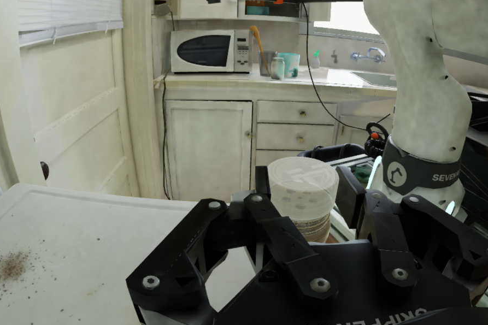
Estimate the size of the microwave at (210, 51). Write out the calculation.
Physical span ≈ 46.8 cm
Edge pixels: (170, 51), (252, 51)
Span in pixels = 252 - 170 = 82 px
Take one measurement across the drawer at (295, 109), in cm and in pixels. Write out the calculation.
Physical span ≈ 12.2 cm
Edge pixels: (295, 123), (296, 101)
Span in pixels = √((296 - 295)² + (123 - 101)²) = 22 px
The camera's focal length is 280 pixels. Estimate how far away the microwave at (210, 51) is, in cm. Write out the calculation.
Distance = focal length × physical span / span in pixels = 280 × 46.8 / 82 = 159.8 cm
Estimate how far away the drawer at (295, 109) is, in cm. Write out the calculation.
Distance = focal length × physical span / span in pixels = 280 × 12.2 / 22 = 155.3 cm
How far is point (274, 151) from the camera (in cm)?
160.4
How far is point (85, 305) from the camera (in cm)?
18.7
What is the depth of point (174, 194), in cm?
173.3
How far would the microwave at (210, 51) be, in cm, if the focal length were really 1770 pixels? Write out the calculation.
Distance = focal length × physical span / span in pixels = 1770 × 46.8 / 82 = 1010.2 cm
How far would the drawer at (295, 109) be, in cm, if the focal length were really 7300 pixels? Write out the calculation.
Distance = focal length × physical span / span in pixels = 7300 × 12.2 / 22 = 4048.2 cm
